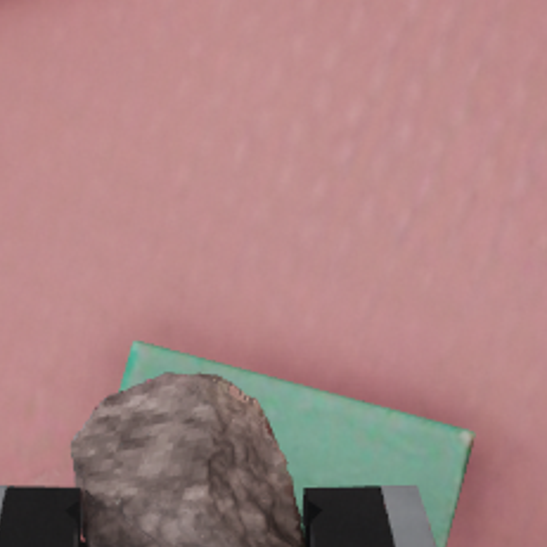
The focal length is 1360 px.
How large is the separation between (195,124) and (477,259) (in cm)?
5.8

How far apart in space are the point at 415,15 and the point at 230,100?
1.50 inches

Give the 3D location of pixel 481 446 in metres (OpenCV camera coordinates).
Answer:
(0.038, 0.032, 0.249)

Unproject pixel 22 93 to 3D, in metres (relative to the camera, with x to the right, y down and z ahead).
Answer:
(-0.048, -0.034, 0.261)

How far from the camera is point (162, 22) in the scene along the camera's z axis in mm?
263

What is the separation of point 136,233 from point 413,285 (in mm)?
53

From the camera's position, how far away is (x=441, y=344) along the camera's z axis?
0.826 ft

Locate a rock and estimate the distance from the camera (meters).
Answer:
(171, 531), 0.166 meters

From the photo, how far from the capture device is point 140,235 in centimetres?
25.6

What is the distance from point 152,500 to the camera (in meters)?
0.167

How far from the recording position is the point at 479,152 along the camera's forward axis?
0.258 meters

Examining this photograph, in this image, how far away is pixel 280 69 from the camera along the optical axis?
0.261 m

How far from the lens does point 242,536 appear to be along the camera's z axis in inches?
6.52

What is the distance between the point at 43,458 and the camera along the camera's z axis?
0.249 meters

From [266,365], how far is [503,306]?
45 millimetres
